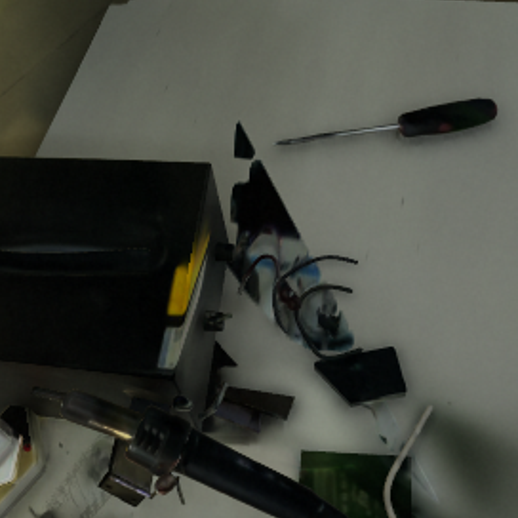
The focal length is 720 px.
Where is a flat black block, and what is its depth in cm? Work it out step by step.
Position in the image: (355, 372)
Edge pixels: (329, 385), (401, 370)
Span in pixels = √((401 - 329)² + (385 - 370)²) = 74 px
Physical span ≈ 6.3 cm
Depth = focal length × physical span / span in pixels = 720 × 6.3 / 74 = 61.3 cm
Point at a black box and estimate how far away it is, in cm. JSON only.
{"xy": [107, 252], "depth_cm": 57.5}
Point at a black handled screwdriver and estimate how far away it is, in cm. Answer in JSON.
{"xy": [459, 117], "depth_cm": 74.1}
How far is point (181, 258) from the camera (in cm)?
57.2
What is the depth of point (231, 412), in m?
0.627
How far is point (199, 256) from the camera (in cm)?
58.7
